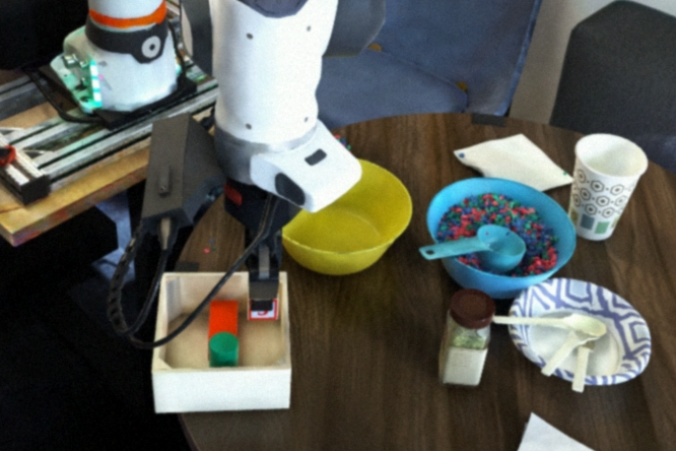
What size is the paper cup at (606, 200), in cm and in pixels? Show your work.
Physical span: about 13.3 cm
Opposite edges: (602, 239), (613, 135)
Span in the image = sqrt((613 - 602)^2 + (239 - 135)^2) = 105 px
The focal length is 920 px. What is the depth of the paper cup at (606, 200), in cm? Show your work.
Depth = focal length * physical span / span in the image = 920 * 13.3 / 105 = 116.5 cm
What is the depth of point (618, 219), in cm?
120.8
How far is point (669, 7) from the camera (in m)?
2.554
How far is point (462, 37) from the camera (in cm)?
276.7
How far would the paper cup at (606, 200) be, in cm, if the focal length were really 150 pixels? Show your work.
Depth = focal length * physical span / span in the image = 150 * 13.3 / 105 = 19.0 cm
